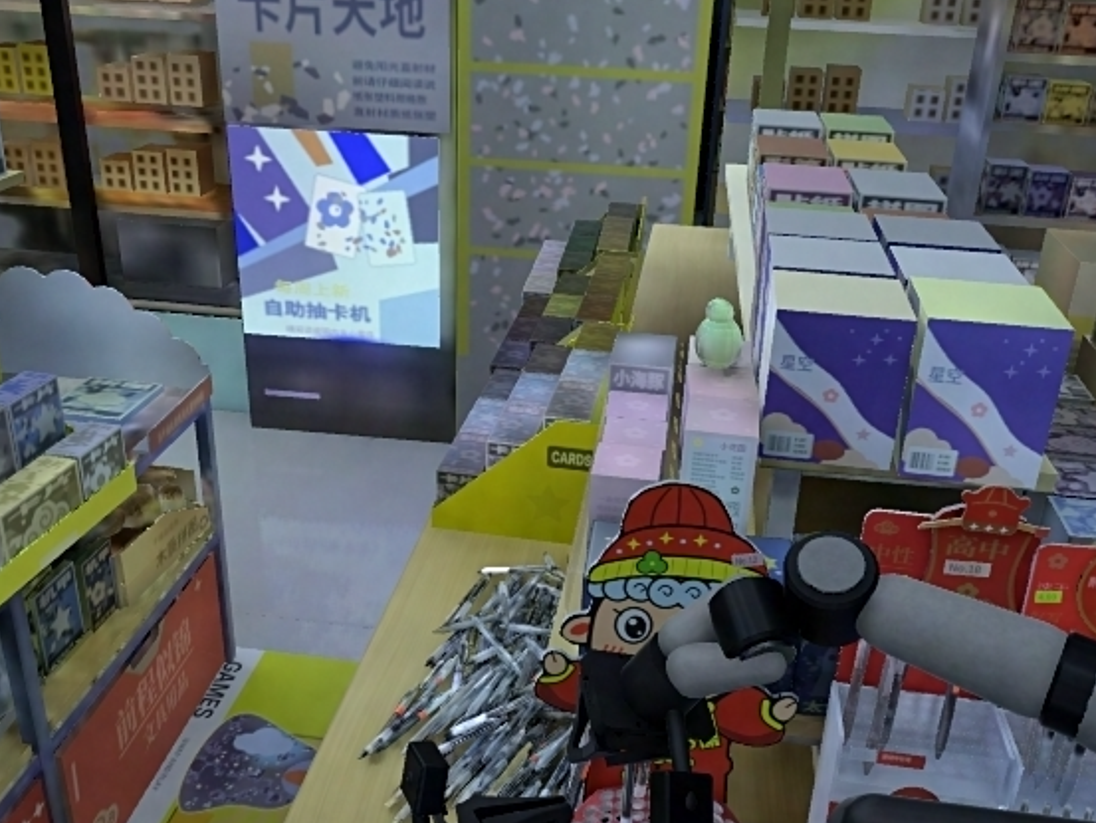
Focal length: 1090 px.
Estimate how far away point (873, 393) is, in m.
1.098
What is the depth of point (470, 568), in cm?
173.0
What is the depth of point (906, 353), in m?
1.075
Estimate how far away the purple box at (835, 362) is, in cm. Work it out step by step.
True span: about 20.3 cm
Endpoints: (825, 463), (845, 275)
Span in pixels = sqrt((845 - 825)^2 + (463 - 275)^2) = 189 px
Depth = focal length * true span / span in pixels = 1090 * 20.3 / 189 = 117.1 cm
